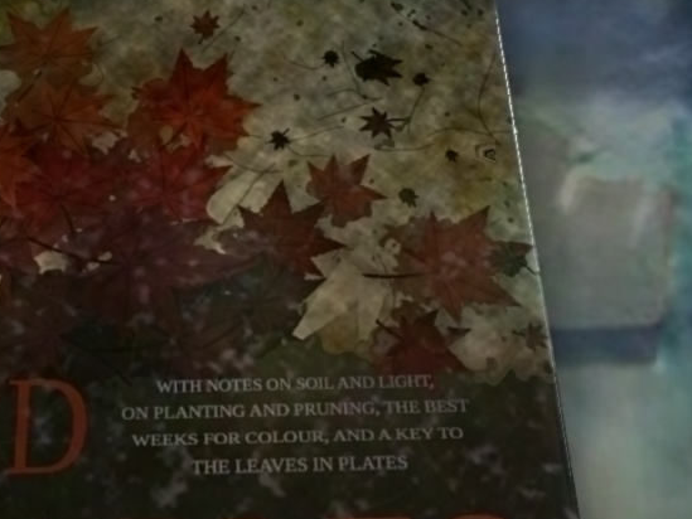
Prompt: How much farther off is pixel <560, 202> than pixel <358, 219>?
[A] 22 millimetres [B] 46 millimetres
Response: B

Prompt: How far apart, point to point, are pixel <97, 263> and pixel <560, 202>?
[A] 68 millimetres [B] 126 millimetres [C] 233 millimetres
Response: B

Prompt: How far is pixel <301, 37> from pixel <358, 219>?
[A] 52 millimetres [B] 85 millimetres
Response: A

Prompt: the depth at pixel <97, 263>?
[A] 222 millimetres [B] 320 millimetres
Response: A

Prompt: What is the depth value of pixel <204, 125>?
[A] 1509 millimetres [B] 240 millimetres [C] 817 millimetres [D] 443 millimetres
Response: B

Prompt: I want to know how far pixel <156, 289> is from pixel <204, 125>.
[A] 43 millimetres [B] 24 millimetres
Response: A

